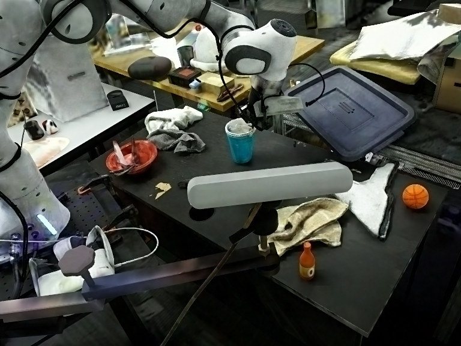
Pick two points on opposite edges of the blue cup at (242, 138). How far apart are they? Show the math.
Physical size ~ 13.9 cm
Opposite edges: (237, 118), (249, 160)
Size in pixels = sqrt((249 - 237)**2 + (160 - 118)**2) = 44 px
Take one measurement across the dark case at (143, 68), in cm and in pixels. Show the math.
Physical size ~ 21.1 cm
Opposite edges: (127, 71), (171, 65)
Size in pixels = sqrt((171 - 127)**2 + (71 - 65)**2) = 44 px
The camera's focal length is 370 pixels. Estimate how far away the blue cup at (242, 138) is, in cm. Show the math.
Distance from the camera = focal length * physical size / size in pixels = 370 * 13.9 / 44 = 116.9 cm
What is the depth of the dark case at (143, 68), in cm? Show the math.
Distance from the camera = focal length * physical size / size in pixels = 370 * 21.1 / 44 = 177.4 cm
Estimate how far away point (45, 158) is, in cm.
153.6
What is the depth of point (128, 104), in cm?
179.7
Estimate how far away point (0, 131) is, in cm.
76.7
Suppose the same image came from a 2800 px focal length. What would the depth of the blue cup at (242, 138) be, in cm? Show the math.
Distance from the camera = focal length * physical size / size in pixels = 2800 * 13.9 / 44 = 884.5 cm
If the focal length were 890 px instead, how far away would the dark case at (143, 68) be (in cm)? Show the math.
Distance from the camera = focal length * physical size / size in pixels = 890 * 21.1 / 44 = 426.8 cm
